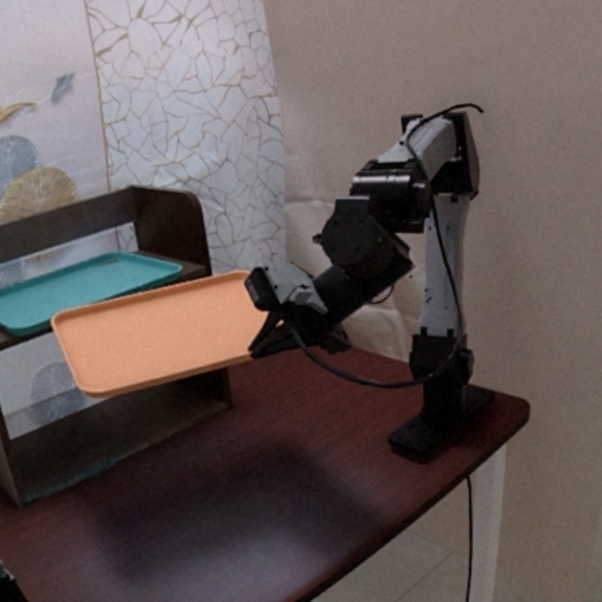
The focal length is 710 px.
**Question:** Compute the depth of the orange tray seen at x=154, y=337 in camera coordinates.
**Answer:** The orange tray seen at x=154, y=337 sits about 865 millimeters away.

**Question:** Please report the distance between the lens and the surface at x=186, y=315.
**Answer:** Estimated at 916 millimeters.

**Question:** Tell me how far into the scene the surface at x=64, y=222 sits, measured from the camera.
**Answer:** It's roughly 1116 millimeters from the lens.

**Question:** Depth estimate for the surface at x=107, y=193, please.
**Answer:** That's 1164 millimeters.

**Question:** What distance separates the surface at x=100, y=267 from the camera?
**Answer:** The surface at x=100, y=267 sits about 1170 millimeters away.

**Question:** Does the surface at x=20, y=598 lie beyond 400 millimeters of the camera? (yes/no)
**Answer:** Yes.

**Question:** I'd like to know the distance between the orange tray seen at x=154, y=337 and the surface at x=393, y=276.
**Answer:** Looks like 308 millimeters.

